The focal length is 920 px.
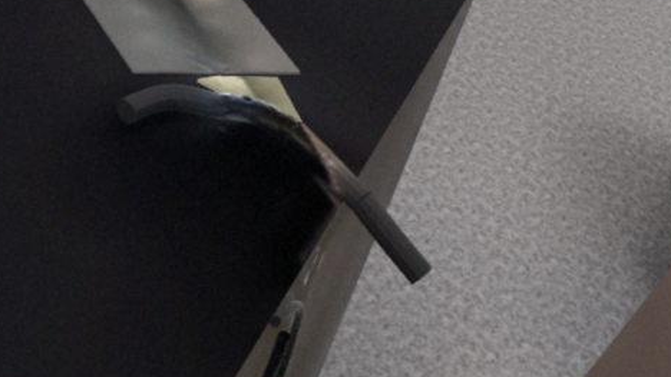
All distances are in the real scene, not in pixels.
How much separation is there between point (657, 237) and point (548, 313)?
260 mm

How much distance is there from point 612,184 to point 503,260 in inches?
10.78

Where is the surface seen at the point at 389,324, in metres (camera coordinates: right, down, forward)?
(0.065, 0.164, 1.108)

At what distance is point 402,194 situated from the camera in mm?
1269

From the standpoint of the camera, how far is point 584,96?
153.2cm

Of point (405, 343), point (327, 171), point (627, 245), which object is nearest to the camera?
point (327, 171)

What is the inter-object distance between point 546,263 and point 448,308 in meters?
0.18

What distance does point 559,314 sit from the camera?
118.4 centimetres

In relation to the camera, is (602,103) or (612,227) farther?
(602,103)

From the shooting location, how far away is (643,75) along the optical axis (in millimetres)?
1619

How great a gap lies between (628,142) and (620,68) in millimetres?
202

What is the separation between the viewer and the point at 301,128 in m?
0.40

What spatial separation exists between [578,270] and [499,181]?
175 mm

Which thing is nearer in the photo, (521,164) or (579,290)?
(579,290)

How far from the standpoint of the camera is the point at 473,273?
1.20 m

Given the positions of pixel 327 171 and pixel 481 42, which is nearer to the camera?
pixel 327 171

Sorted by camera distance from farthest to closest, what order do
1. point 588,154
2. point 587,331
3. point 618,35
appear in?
1. point 618,35
2. point 588,154
3. point 587,331

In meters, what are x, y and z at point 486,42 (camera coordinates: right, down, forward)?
(0.259, -0.251, 1.575)

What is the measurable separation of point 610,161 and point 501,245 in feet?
0.98

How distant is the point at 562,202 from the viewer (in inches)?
52.56

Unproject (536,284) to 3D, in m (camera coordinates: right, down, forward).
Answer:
(0.265, 0.126, 1.211)

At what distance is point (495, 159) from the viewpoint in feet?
4.48

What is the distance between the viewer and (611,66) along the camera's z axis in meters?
1.61
